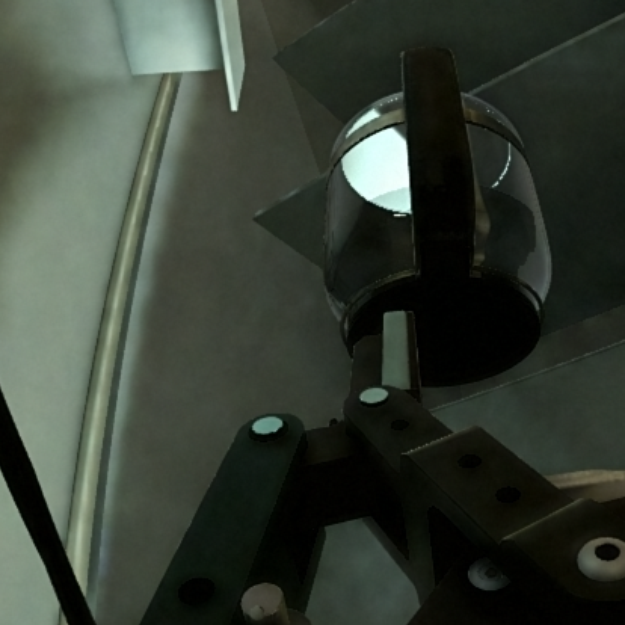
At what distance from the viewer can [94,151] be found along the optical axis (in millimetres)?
408

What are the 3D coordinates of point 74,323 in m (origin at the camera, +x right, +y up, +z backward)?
(-0.134, -0.007, -0.381)

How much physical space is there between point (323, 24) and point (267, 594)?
0.642 m

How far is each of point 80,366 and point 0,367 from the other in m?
0.098

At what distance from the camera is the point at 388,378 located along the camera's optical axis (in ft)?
0.424

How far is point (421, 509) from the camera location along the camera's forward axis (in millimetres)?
96

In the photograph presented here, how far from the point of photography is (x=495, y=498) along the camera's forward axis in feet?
0.272

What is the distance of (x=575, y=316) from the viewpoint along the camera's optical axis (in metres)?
0.673

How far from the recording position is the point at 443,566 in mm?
99

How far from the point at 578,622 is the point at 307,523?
0.061 m

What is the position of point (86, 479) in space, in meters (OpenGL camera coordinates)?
(-0.125, -0.091, -0.365)

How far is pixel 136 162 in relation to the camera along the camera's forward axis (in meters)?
0.496

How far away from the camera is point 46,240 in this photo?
34.2 centimetres
